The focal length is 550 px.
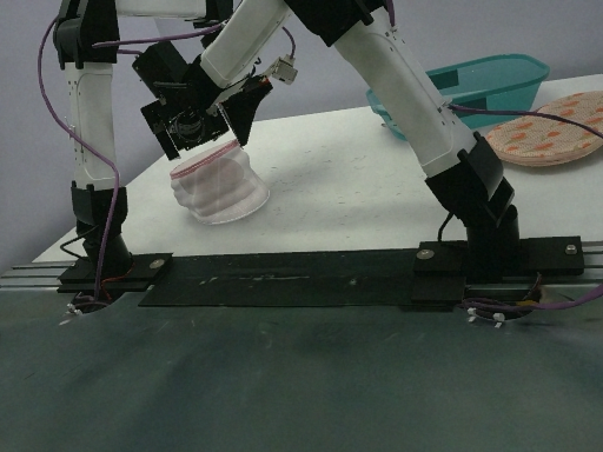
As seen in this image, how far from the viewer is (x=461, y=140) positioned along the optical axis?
629mm

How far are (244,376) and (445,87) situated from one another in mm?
908

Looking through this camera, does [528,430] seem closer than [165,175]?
Yes

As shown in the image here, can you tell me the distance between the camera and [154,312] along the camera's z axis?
0.805m

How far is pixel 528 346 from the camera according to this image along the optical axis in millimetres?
574

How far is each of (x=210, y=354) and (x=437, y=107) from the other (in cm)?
40.8

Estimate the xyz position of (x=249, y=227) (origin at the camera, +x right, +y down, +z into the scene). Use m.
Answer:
(-0.094, 0.003, 0.977)

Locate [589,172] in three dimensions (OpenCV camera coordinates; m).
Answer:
(0.455, -0.085, 0.861)

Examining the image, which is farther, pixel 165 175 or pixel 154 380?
pixel 165 175

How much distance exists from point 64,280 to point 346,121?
764 millimetres

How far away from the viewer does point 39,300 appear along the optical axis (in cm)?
92.3

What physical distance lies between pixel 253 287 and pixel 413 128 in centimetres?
32.8

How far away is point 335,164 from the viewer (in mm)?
1142

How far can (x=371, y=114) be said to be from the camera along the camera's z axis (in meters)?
1.370

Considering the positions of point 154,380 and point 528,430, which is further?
point 154,380

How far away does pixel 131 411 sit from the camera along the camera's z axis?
0.632 m

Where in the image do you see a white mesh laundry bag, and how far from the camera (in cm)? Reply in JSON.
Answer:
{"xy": [222, 167], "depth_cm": 100.7}

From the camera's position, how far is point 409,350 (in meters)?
0.611
